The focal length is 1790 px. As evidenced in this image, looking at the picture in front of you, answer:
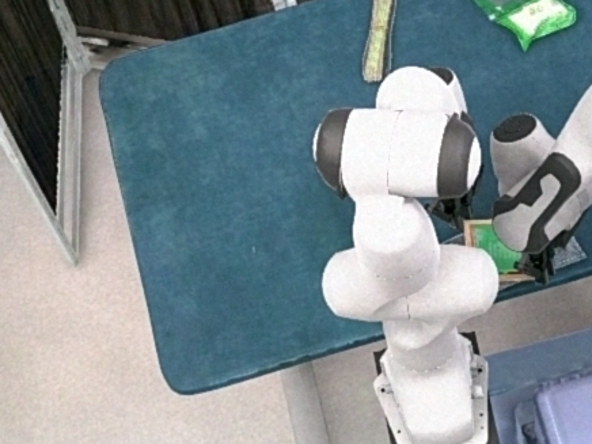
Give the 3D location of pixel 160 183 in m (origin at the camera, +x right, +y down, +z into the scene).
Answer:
(-0.239, -0.067, 3.175)

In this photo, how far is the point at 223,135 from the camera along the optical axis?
3.21m

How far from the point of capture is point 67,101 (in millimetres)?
4032

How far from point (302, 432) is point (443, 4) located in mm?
952

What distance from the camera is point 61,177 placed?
3.93 meters

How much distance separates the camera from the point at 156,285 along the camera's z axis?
307.6cm

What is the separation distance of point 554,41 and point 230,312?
76.5cm

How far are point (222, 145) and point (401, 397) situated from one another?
638 mm

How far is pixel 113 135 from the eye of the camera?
10.632ft

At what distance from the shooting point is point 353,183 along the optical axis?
2334 millimetres

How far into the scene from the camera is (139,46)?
4.08m

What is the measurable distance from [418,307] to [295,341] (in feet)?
1.48

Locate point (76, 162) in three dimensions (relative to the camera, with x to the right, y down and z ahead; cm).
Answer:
(-49.7, -13.6, 407.9)

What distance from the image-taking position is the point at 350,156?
91.06 inches

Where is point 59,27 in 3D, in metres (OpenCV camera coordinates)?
(-0.534, -0.438, 4.053)

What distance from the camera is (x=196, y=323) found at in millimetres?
3028
